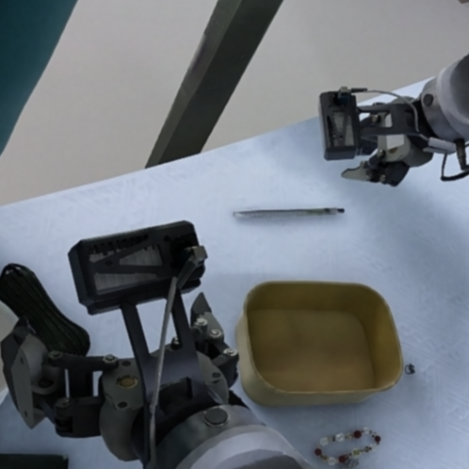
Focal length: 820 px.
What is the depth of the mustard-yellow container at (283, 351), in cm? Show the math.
Physical size ~ 17.3 cm
Edge pixels: (236, 345), (399, 338)
Apparent size = sqrt((399 - 236)**2 + (345 - 338)**2) = 163 px
Depth = focal length * physical size / apparent size = 820 * 17.3 / 163 = 87.0 cm
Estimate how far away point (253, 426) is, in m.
0.428
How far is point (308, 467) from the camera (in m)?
0.434
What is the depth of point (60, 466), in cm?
71.2
